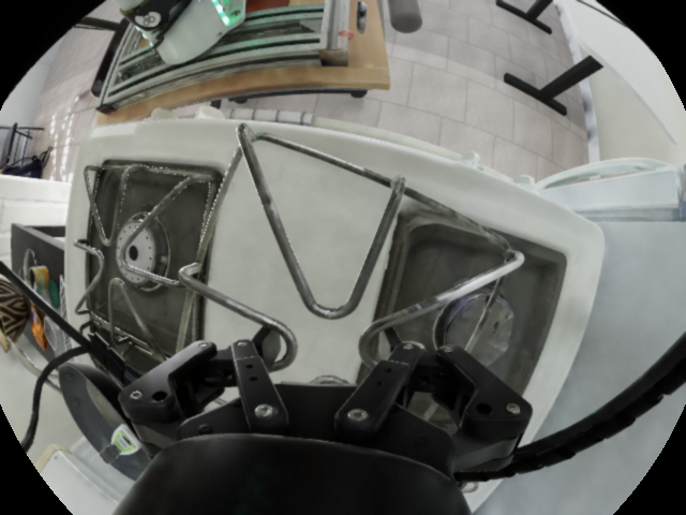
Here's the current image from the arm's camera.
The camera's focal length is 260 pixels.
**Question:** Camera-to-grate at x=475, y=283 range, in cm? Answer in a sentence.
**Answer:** Measured from the camera, the grate at x=475, y=283 is 13.6 centimetres away.

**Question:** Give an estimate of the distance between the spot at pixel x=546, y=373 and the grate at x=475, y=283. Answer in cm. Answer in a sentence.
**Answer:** The estimated distance from the grate at x=475, y=283 to the spot at pixel x=546, y=373 is 24.7 centimetres.

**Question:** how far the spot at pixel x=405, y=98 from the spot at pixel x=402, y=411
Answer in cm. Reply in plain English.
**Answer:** Straight-line distance, the spot at pixel x=405, y=98 to the spot at pixel x=402, y=411: 132.0 centimetres.

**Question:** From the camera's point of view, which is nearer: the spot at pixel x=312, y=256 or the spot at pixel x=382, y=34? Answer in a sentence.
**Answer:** In the depth comparison of the spot at pixel x=312, y=256 and the spot at pixel x=382, y=34, the closer one is the spot at pixel x=312, y=256.

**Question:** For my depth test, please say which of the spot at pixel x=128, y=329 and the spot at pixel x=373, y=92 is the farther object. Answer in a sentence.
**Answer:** Depth comparison of the spot at pixel x=128, y=329 and the spot at pixel x=373, y=92: the farther is the spot at pixel x=373, y=92.

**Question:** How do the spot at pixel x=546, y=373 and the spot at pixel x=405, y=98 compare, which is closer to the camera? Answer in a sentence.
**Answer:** Of the two, the spot at pixel x=546, y=373 and the spot at pixel x=405, y=98, the one nearest the camera is the spot at pixel x=546, y=373.

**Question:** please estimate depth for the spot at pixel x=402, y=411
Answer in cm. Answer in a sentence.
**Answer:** The range from the camera to the spot at pixel x=402, y=411 is 7.0 centimetres.

